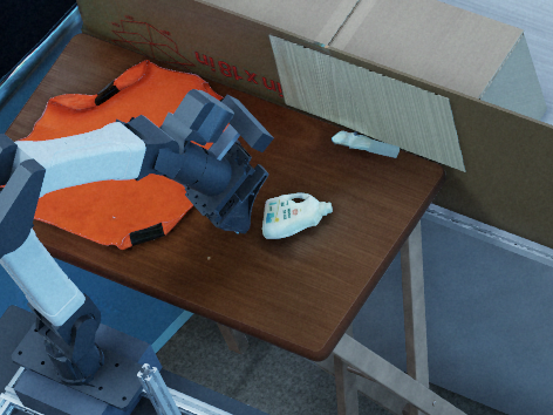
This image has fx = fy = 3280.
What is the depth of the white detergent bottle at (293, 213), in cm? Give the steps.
True size ~ 9.7 cm
Opposite edges: (262, 221), (331, 204)
Size in the image = sqrt((331 - 262)**2 + (221 - 204)**2) = 71 px
Depth = focal length * true size / size in the image = 3280 * 9.7 / 71 = 448.1 cm
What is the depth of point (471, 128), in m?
4.377
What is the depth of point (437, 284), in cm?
482.0
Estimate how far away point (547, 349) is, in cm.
479.0
